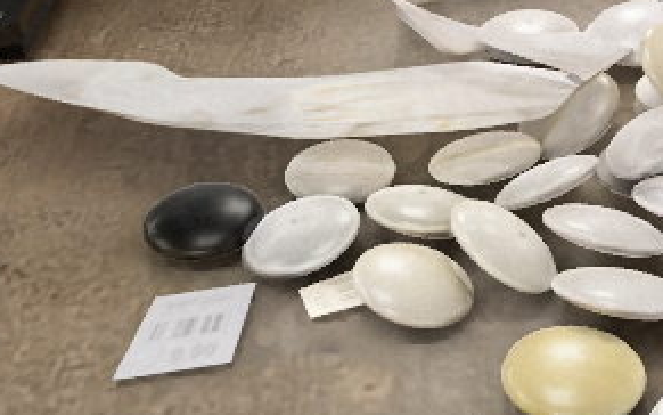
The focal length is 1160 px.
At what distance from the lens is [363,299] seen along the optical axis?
37.2 centimetres

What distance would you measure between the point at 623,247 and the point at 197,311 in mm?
141

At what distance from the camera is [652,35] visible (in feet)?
1.40

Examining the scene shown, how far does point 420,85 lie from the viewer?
0.47m

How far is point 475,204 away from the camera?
0.39m

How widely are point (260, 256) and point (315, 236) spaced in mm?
21

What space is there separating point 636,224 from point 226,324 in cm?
13.9

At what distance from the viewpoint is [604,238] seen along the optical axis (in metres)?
0.37

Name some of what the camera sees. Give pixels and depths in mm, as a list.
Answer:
- white paper label [203,315]: 388 mm
- yellow round disc [598,375]: 336 mm

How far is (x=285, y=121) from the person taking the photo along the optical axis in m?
0.45

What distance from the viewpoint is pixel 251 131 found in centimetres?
43.7

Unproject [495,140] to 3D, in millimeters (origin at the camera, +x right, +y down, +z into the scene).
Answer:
(61, -25, 437)

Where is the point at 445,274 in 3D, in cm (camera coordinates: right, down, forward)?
(3.7, 2.2, 38.1)

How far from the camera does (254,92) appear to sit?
49.1cm

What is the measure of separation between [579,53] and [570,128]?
4.0 cm
